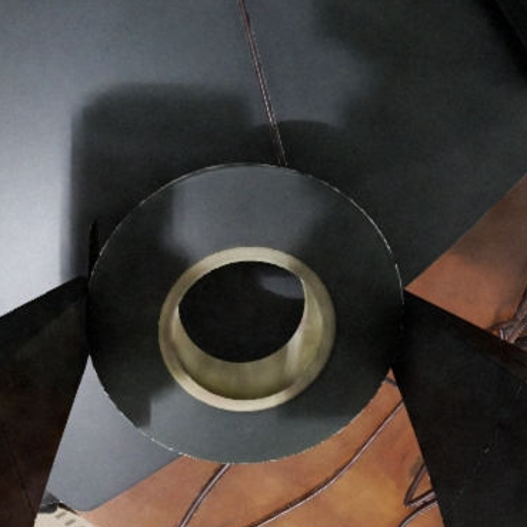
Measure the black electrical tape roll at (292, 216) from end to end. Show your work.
Actual size ~ 7.1 cm
Edge pixels: (86, 313), (402, 313)
Apparent size = 402 - 86 = 316 px
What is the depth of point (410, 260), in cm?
13.4
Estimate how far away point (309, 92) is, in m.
0.123
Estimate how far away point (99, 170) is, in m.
0.130
